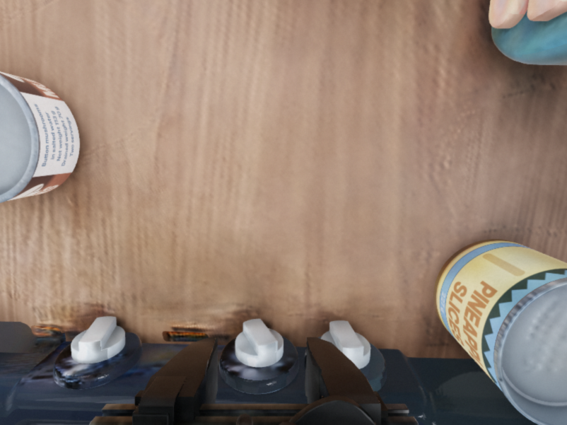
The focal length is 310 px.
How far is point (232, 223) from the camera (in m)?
0.182
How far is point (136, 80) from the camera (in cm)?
17.1
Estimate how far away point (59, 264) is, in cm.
19.0
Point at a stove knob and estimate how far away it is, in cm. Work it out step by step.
Position in the image: (266, 341)
Edge pixels: (235, 342), (283, 342)
Span in the image = 283 - 235 = 48 px
Physical span ≈ 2.6 cm
Distance from the camera = focal length · physical span / span in the image = 310 · 2.6 / 48 = 16.8 cm
